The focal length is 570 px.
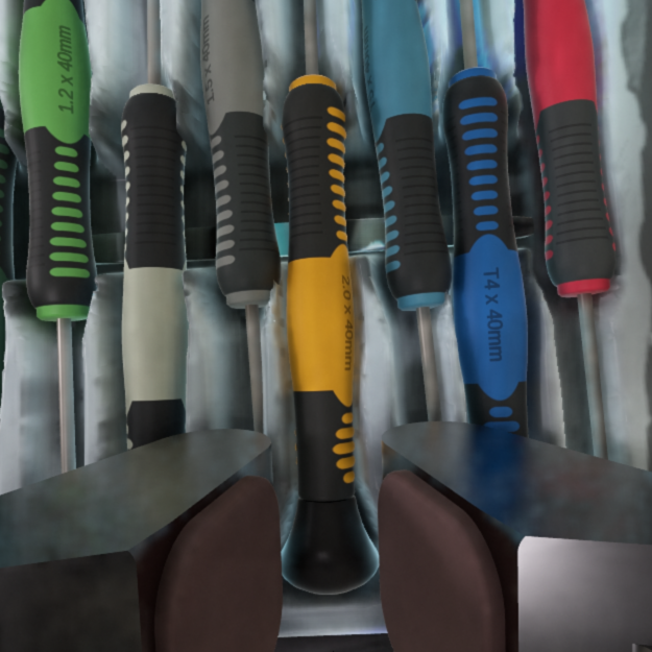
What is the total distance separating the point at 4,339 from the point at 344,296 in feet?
0.223

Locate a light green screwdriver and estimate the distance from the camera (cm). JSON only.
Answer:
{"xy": [57, 135], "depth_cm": 11.2}

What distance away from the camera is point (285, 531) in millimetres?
115

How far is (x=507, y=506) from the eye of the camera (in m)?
0.066

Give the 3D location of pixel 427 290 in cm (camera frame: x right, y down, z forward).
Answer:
(1.9, -0.7, 10.9)

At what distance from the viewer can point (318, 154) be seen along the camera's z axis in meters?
0.111

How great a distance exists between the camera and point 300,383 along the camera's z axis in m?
0.108

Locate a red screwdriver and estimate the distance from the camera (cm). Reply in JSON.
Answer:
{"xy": [548, 66], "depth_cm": 11.3}

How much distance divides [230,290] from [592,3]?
94 mm

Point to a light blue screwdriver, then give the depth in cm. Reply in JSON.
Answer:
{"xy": [406, 198], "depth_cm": 11.1}

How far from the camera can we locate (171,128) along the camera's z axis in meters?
0.113

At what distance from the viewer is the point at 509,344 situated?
0.351 feet

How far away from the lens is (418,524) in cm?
7.5

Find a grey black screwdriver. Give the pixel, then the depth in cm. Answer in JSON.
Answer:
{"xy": [258, 258], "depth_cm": 10.9}

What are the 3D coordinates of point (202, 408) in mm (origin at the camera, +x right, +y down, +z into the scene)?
(-23, 15, 106)

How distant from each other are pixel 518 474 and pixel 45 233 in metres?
0.095

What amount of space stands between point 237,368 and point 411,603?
2.21 inches

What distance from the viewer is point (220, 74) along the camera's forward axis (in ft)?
0.368
